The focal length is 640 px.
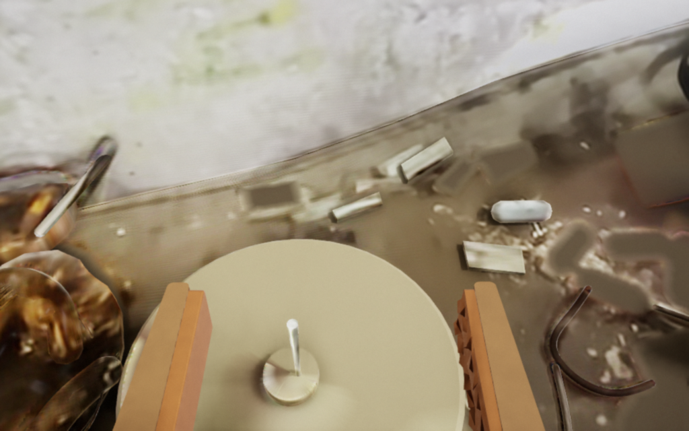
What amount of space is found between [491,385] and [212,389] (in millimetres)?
102

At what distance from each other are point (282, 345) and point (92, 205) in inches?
6.95

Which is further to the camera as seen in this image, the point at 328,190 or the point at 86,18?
the point at 328,190

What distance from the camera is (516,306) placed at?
0.274 meters

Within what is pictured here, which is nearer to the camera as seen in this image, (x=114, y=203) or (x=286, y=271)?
(x=286, y=271)

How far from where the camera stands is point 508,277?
28.3 cm

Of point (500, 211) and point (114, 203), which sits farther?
point (114, 203)

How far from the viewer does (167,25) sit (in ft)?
0.846

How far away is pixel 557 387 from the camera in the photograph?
0.250m

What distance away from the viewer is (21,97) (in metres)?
0.266

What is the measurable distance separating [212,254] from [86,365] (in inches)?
2.86

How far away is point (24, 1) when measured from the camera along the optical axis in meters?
0.235

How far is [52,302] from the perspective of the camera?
22.9 cm

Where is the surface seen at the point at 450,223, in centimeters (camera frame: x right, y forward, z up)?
(5.0, 30.1, -0.4)

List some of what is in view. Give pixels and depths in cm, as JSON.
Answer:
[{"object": "small flat rectangular chip", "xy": [496, 256], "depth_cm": 28.6}]

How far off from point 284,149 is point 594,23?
6.60 inches

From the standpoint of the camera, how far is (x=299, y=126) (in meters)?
0.320

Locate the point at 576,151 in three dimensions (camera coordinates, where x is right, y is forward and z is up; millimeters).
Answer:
(119, 325, 32)
